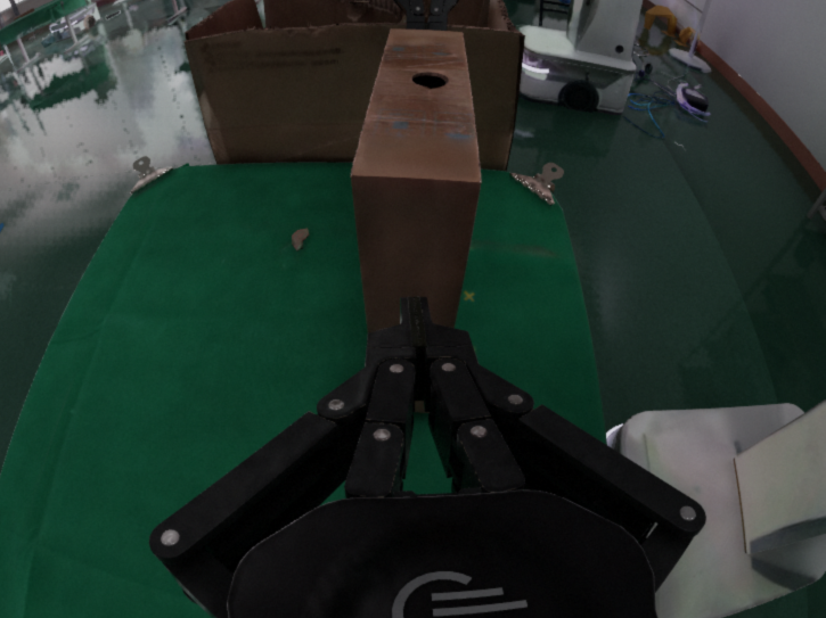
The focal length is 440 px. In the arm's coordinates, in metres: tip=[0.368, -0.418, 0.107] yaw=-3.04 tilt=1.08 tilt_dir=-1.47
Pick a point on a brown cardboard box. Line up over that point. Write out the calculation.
Brown cardboard box: at (425, 97)
Going straight down, the gripper lands at: (405, 455)
Gap right in the image ≈ 0.012 m
Gap up in the image ≈ 0.107 m
Image right, in the arm's axes = (cos(yaw), sin(yaw)) = (cos(-3.04), sin(-3.04)) = (-0.995, -0.101)
Image up, in the arm's axes = (-sin(yaw), cos(yaw)) = (0.101, -0.995)
Move = gap right · image right + gap up · image up = 0.012 · (-0.995, -0.101) + 0.107 · (0.101, -0.995) = (-0.001, -0.108) m
New position = tip + move = (0.368, -0.418) + (-0.001, -0.108) = (0.367, -0.526) m
Length of the move = √((-0.001)² + (-0.108)²) = 0.108 m
Lined up before the move (within 0.02 m)? 0.108 ≥ 0.02, so no
